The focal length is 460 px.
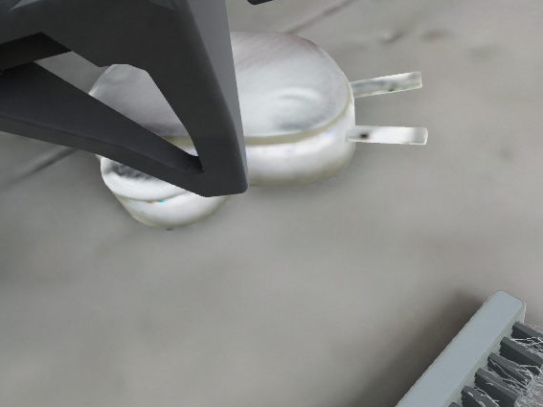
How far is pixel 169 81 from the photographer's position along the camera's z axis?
0.252ft

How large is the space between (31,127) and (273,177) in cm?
7.4

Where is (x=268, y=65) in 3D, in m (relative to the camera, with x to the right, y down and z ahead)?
(-0.001, -0.045, 0.151)

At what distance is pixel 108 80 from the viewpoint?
0.161 meters

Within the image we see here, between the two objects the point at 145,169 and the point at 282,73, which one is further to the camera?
the point at 282,73

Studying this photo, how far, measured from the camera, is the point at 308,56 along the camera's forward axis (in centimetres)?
15.0

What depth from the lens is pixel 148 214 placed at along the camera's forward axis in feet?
0.502

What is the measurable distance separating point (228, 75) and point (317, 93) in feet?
0.191

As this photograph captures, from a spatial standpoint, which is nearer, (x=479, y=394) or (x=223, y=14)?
(x=223, y=14)

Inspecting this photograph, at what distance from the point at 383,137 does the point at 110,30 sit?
0.091m

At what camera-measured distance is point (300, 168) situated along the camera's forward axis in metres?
0.146

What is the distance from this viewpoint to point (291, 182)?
153 millimetres

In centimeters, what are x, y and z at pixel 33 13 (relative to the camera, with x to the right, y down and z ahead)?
(-3.0, -2.4, 6.1)

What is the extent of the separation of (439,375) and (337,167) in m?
0.071

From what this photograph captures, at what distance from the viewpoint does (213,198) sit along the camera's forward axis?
0.154m

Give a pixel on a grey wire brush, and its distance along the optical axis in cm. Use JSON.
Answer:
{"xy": [491, 355], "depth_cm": 10.6}

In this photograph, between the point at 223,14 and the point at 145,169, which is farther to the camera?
the point at 145,169

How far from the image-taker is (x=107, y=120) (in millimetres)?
107

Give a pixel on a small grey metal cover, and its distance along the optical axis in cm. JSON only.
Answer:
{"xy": [307, 119], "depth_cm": 13.6}
